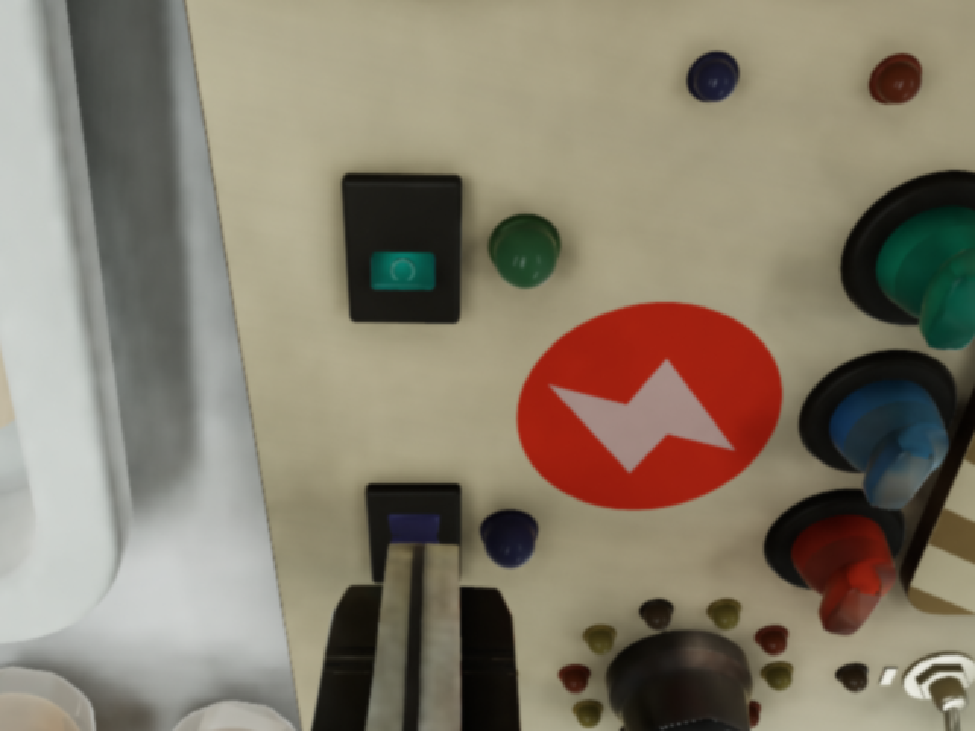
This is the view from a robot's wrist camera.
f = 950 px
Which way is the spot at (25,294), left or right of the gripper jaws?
left
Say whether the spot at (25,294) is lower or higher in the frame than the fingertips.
higher
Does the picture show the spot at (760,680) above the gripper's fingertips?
no
